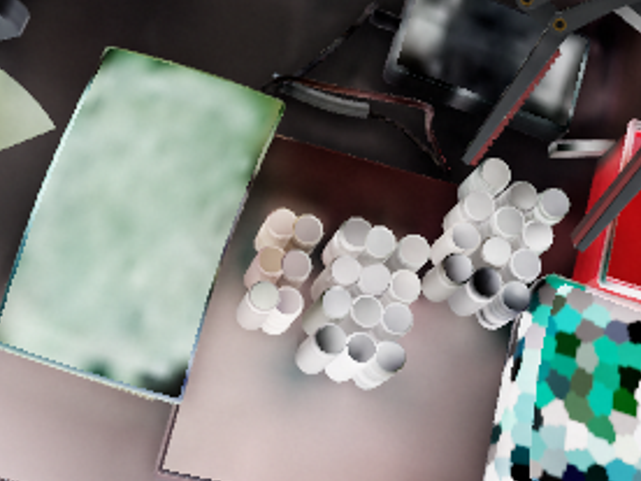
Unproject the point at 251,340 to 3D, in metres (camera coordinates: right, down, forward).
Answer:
(-0.033, 0.048, 0.670)

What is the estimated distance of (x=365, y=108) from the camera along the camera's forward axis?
2.437ft

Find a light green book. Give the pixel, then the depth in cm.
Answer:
(147, 245), 66.3 cm

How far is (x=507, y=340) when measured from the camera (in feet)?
2.279

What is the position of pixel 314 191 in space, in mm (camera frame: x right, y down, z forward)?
(-3, -24, 695)

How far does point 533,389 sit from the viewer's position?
67.0cm

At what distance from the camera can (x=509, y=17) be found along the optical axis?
0.757m

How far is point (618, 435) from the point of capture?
67.4cm

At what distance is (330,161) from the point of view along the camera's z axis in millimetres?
701

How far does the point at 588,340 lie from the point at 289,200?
166mm

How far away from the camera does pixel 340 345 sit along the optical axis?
2.057 feet

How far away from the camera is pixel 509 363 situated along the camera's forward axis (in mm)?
694

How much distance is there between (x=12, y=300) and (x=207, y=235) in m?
0.094
